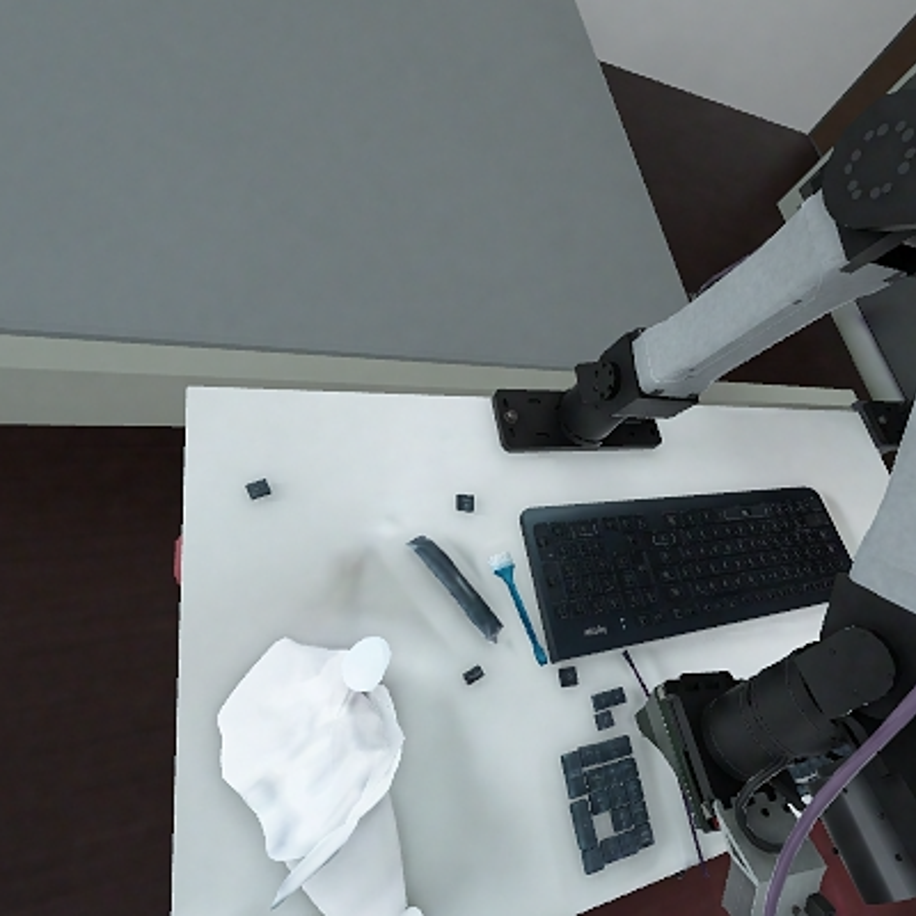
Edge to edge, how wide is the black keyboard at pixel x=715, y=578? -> About 14.6 cm
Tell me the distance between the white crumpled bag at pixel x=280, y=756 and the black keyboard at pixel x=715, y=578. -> About 43.7 cm
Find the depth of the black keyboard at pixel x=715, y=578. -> About 60.4 cm
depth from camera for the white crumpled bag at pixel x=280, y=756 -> About 36.7 cm
